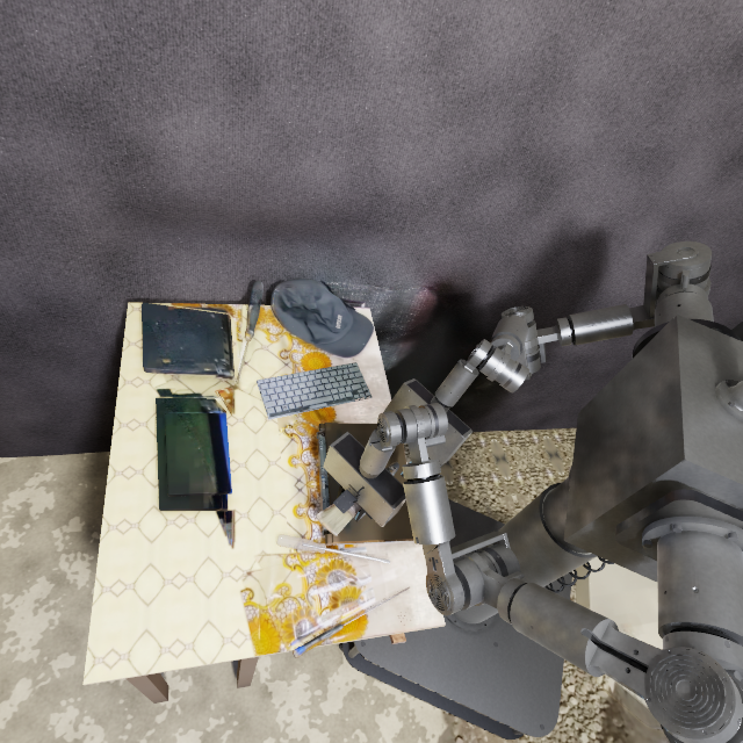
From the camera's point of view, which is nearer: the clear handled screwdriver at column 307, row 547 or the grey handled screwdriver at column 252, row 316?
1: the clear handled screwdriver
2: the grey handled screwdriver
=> 1
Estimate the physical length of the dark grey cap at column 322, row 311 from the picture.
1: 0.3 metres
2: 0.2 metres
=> 1
